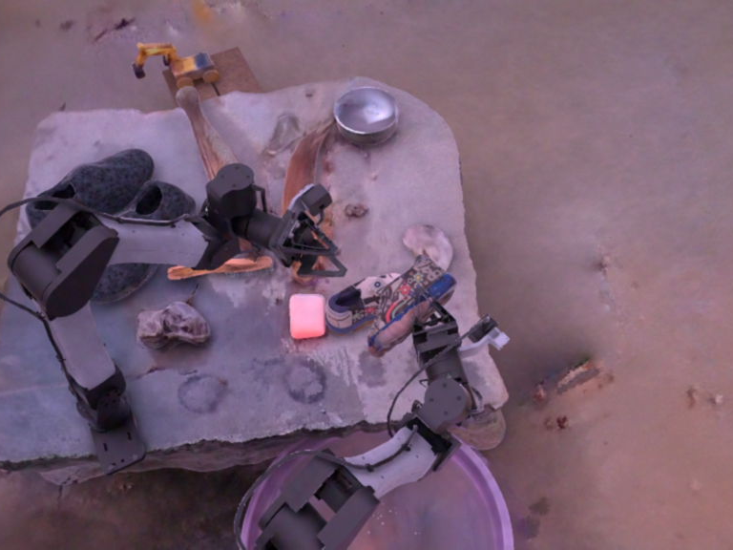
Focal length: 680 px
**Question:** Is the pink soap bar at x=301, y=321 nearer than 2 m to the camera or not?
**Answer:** Yes.

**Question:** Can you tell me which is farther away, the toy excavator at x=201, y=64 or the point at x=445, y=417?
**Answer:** The toy excavator at x=201, y=64, by depth.

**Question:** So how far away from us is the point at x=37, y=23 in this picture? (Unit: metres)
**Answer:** 2.3 m, roughly.

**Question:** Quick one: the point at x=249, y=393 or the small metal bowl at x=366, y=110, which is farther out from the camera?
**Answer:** Farther: the small metal bowl at x=366, y=110

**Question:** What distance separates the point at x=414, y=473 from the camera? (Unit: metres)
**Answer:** 0.9 m or so.

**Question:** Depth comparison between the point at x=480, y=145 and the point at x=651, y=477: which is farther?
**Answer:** My answer is the point at x=480, y=145.

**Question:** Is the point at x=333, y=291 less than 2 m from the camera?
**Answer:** Yes.

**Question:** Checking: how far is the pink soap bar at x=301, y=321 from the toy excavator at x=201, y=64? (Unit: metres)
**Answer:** Roughly 0.9 m in a straight line.

